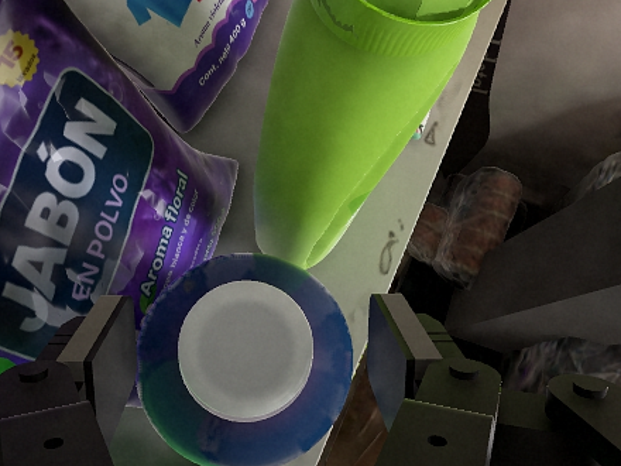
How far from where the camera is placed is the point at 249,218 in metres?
0.432

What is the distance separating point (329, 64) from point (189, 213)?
173mm

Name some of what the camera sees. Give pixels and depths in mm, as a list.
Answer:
- green softener bottle (329, 92): 209 mm

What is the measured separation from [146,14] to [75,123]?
95 mm

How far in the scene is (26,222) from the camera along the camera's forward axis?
0.282 meters

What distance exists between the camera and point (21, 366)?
0.350ft

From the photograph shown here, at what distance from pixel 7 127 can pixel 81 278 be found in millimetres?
77

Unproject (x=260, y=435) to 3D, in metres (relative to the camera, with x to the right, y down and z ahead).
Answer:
(-0.013, 0.054, 0.174)

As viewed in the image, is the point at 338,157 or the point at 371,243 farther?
the point at 371,243

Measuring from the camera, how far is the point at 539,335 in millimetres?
1059

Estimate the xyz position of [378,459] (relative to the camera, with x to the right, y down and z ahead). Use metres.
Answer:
(0.008, 0.027, 0.080)

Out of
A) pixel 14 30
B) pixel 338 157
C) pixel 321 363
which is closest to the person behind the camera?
pixel 321 363

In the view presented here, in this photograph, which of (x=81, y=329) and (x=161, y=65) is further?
(x=161, y=65)

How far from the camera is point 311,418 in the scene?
180 millimetres

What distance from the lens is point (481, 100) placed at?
3.741ft

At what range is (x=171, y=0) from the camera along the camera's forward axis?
36.9 centimetres

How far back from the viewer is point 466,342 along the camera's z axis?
4.373 feet

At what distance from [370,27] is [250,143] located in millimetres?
267
